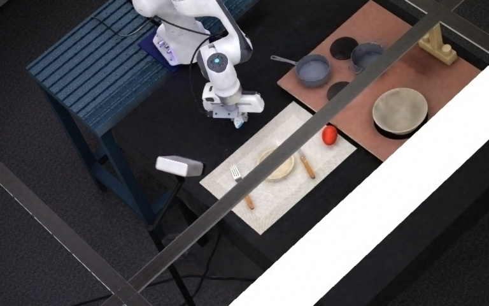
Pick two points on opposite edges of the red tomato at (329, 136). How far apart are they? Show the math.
Real size ≈ 6.4 cm
Endpoints: (329, 125), (329, 145)
Size in pixels = 145 − 125 = 20 px
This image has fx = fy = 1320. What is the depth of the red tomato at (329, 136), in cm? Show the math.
Distance = focal length × real size ÷ size in pixels = 1320 × 6.4 ÷ 20 = 422.4 cm
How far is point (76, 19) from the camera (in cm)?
613.2
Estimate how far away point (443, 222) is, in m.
4.106
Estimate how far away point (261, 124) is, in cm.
448.8
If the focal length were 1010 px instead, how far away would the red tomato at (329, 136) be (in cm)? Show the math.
Distance = focal length × real size ÷ size in pixels = 1010 × 6.4 ÷ 20 = 323.2 cm
